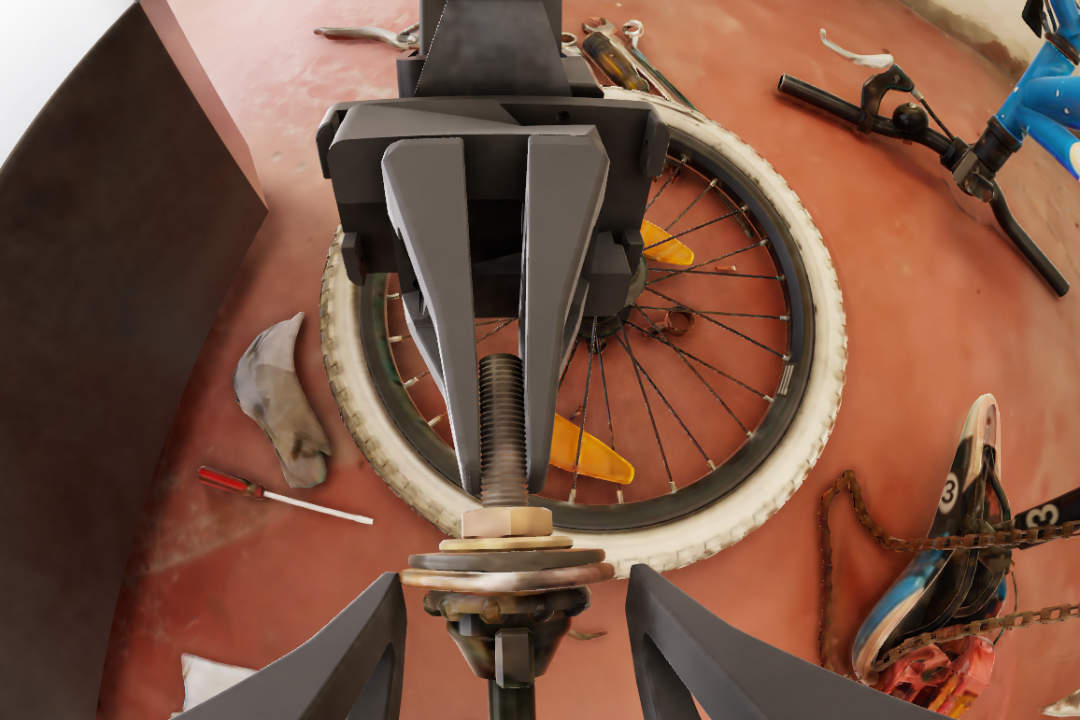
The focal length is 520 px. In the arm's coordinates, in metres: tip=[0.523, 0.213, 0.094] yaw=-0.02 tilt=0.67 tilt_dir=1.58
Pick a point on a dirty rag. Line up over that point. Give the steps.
Dirty rag: at (262, 397)
Going straight down, the gripper lands at: (516, 590)
Gap right in the picture ≈ -0.168 m
Gap up in the picture ≈ 0.097 m
Picture right, in the arm's axes = (cos(yaw), sin(yaw)) = (cos(-0.02), sin(-0.02)) = (1.000, -0.020)
Picture up, in the arm's axes = (-sin(yaw), cos(yaw)) = (0.020, 1.000)
Move = gap right * picture right + gap up * picture up = -0.168 * (1.000, -0.020) + 0.097 * (0.020, 1.000) = (-0.166, 0.100) m
New position = tip + move = (0.523, 0.213) + (-0.166, 0.100) = (0.357, 0.313) m
Distance to move = sqrt((-0.166)^2 + 0.100^2) = 0.194 m
Lined up already (within 0.02 m)? 0.194 >= 0.02, so no
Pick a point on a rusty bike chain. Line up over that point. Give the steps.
Rusty bike chain: at (1015, 533)
Going straight down, the gripper lands at: (516, 590)
Gap right in the picture ≈ 0.287 m
Gap up in the picture ≈ -0.037 m (measured in the arm's xy plane; from this camera angle, the point appears above the landing spot)
Picture right, in the arm's axes = (cos(yaw), sin(yaw)) = (cos(-0.02), sin(-0.02)) = (1.000, -0.020)
Picture up, in the arm's axes = (-sin(yaw), cos(yaw)) = (0.020, 1.000)
Move = gap right * picture right + gap up * picture up = 0.287 * (1.000, -0.020) + (-0.037) * (0.020, 1.000) = (0.286, -0.043) m
New position = tip + move = (0.523, 0.213) + (0.286, -0.043) = (0.809, 0.170) m
Distance to move = sqrt(0.286^2 + (-0.043)^2) = 0.289 m
Lined up already (within 0.02 m)? 0.289 >= 0.02, so no
